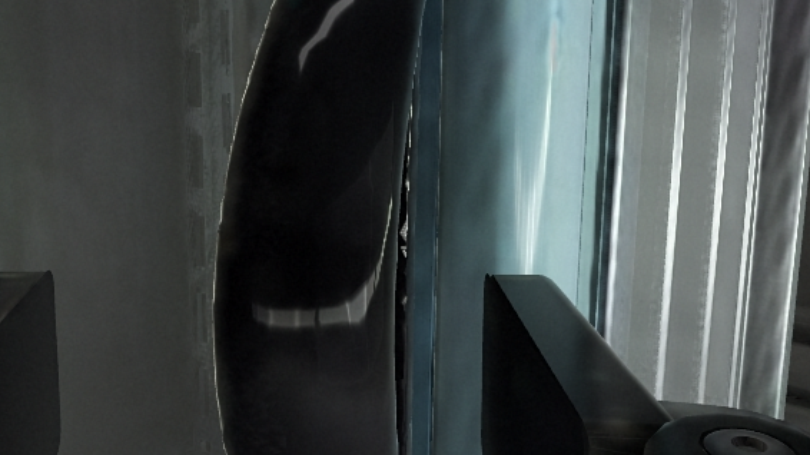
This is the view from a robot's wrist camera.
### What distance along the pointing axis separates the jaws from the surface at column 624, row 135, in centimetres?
Close to 3.6 centimetres.

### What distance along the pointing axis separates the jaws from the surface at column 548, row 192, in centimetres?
Close to 2.4 centimetres.

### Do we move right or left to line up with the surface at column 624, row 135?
Looks like right.

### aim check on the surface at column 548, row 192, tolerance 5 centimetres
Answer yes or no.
yes

